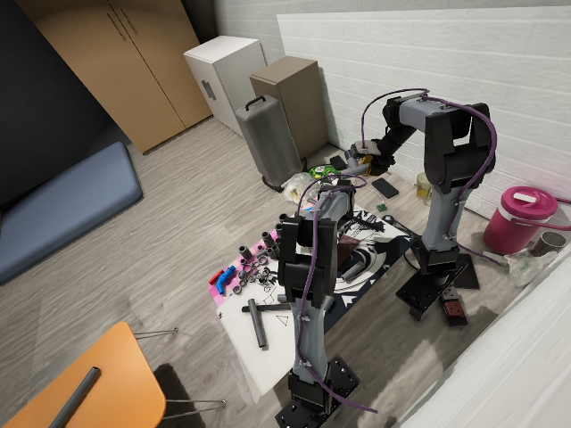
Euclidean the pink water bottle seen at [508, 233]–the orange table seen at [142, 406]	132cm.
the smoky cup seen at [553, 240] distance from lens	88cm.
distance from camera to the orange table seen at [142, 406]	70cm.
the clear plastic bag seen at [525, 268] distance from the smoky cup seen at [553, 240]	16cm.
